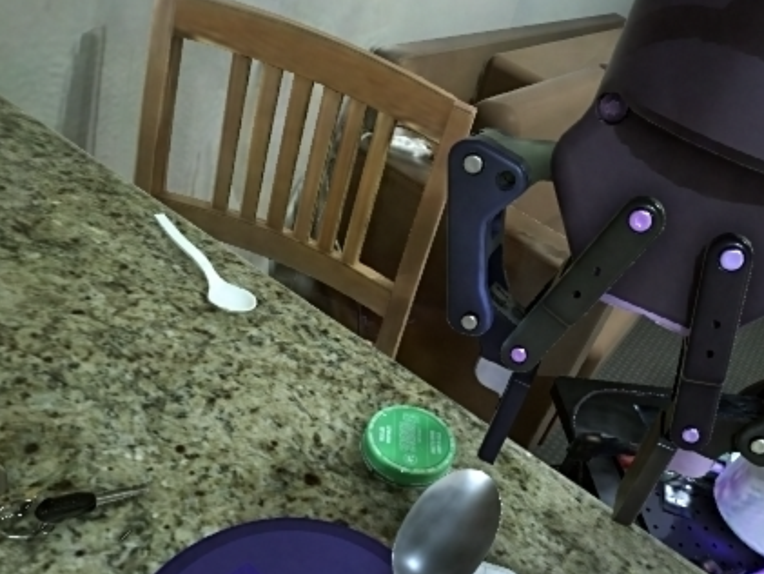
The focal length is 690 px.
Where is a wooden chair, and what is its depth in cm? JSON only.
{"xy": [351, 278], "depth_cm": 111.6}
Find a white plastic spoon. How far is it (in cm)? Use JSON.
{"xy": [216, 286], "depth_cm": 60.5}
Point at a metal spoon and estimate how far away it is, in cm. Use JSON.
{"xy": [440, 522], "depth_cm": 27.4}
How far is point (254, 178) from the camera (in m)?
1.082
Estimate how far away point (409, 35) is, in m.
1.664
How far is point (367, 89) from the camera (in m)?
0.981
